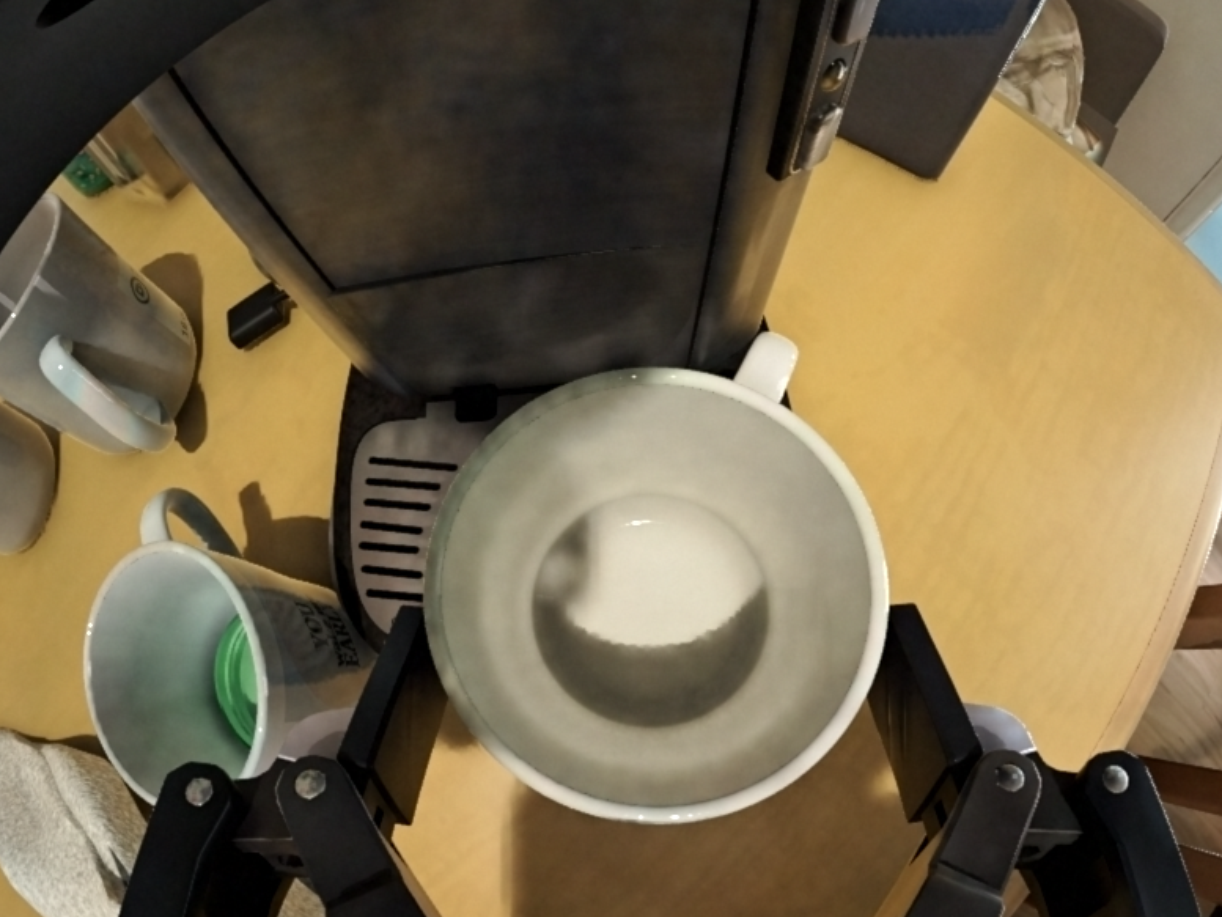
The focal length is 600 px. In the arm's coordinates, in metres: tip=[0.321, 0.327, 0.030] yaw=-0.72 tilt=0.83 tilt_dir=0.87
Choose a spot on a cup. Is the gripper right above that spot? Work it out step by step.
Cup: pixel (677, 653)
Spot straight below the gripper: (654, 610)
Gap right in the picture ~ 0.007 m
Gap up in the picture ~ -0.013 m
Picture right, in the arm's axes = (cos(yaw), sin(yaw)) = (cos(-0.72), sin(-0.72)) = (0.752, -0.659)
Picture up, in the arm's axes = (-sin(yaw), cos(yaw)) = (0.659, 0.752)
Move = gap right * picture right + gap up * picture up = 0.007 * (0.752, -0.659) + (-0.013) * (0.659, 0.752) = (-0.003, -0.014) m
New position = tip + move = (0.321, 0.327) + (-0.003, -0.014) = (0.318, 0.313) m
Distance to move = sqrt((-0.003)**2 + (-0.014)**2) = 0.014 m
Lined up (within 0.02 m)? 0.014 < 0.02, so yes
